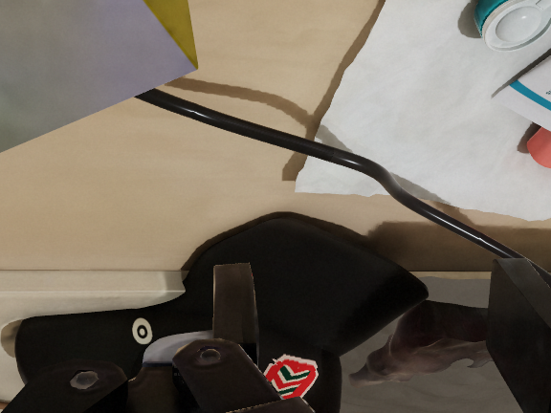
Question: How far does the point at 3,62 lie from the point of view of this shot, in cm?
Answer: approximately 14 cm

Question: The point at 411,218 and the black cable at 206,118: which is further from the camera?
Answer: the point at 411,218

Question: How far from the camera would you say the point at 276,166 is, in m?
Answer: approximately 0.42 m

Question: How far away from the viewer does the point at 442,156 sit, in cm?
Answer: approximately 42 cm

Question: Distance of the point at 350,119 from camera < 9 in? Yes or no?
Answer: no

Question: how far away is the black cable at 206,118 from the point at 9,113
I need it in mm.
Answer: approximately 164 mm

